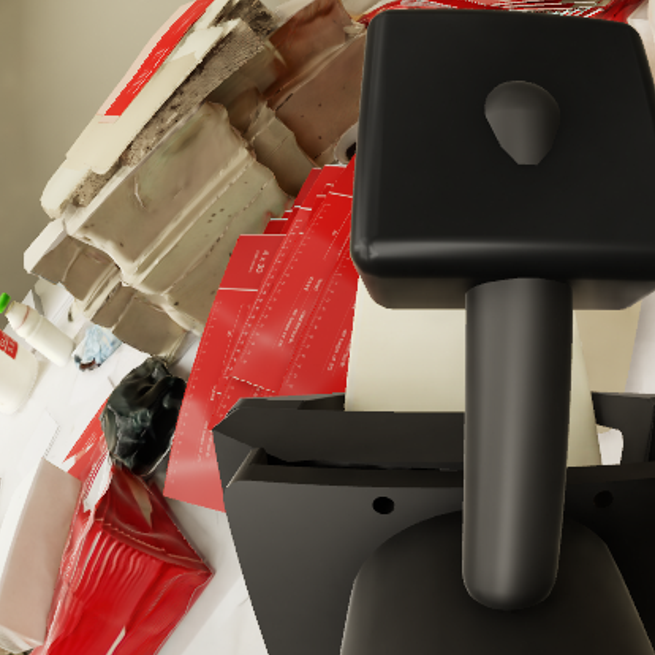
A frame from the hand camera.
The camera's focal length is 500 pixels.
What is the distance between the camera and the white block at pixel (30, 595)? Answer: Looks like 19.2 inches.
What is the distance between the camera and pixel (336, 86)? Answer: Looks like 28.9 inches.
What is the distance between the camera and the black plastic bag at pixel (154, 408)? Answer: Looks like 23.6 inches.
What is the distance between the camera and pixel (54, 339)? Answer: Looks like 36.1 inches.
What is the distance between the camera and pixel (331, 543)? Answer: Looks like 3.5 inches.
What is the distance between the camera and pixel (97, 269)? Answer: Looks like 25.0 inches.
Tell me the distance between the camera and pixel (59, 654). Answer: 15.5 inches.
If you stretched a string from the white block at pixel (30, 595) straight to pixel (54, 339), how long would it be? Answer: Straight line: 21.6 inches.
